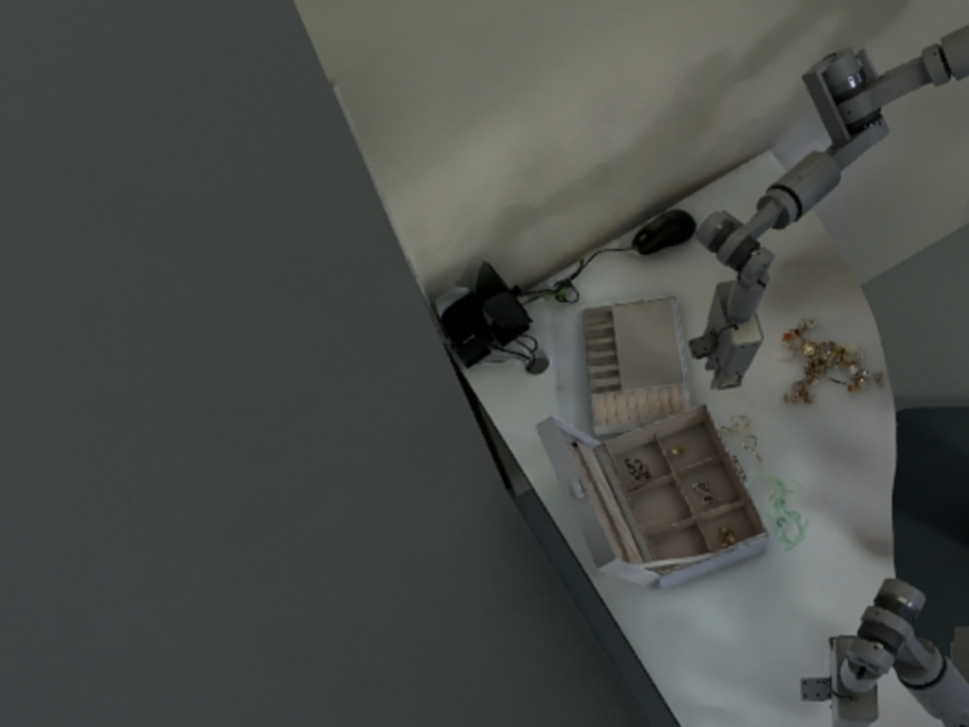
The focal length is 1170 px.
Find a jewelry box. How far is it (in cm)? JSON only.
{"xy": [645, 531], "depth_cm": 176.3}
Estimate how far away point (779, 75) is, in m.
1.831
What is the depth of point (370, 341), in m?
2.848
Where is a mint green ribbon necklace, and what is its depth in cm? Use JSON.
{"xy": [779, 522], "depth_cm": 172.9}
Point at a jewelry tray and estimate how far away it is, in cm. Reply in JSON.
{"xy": [599, 352], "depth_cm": 187.9}
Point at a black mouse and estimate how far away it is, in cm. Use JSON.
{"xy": [664, 229], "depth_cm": 192.3}
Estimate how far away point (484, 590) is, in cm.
255.5
